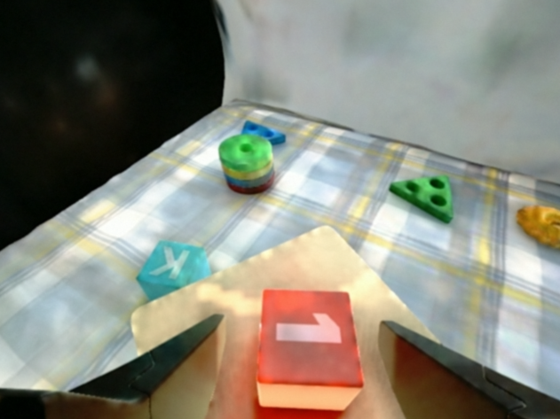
### How far ahead, along the approach direction, is the blue ring at (264, 178) from the gripper fingers, in m?
0.148 metres

### The red ring at (264, 187) or the green triangle at (429, 197): which one is nearer the fingertips?
The red ring

### left or right of the jaws: the multicoloured cylindrical toy at (248, 175)
Left

### End effector frame, image vertical: up or down toward pixel (368, 155)?
Up

